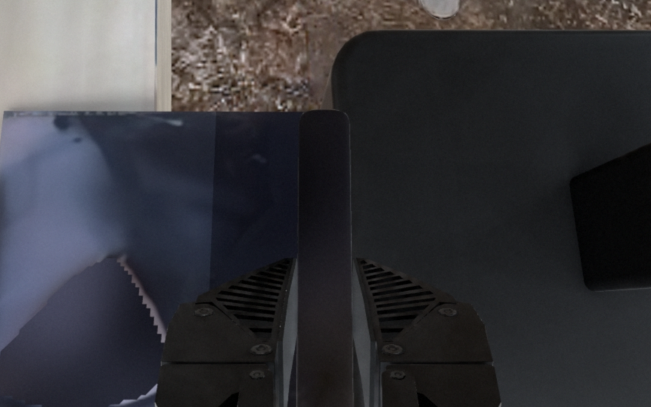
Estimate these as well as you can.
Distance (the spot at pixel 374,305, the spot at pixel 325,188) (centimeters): 6
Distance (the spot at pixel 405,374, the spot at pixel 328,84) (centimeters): 63
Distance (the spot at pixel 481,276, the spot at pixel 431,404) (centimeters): 57
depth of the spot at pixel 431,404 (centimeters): 9
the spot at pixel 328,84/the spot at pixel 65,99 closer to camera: spot at pixel 65,99
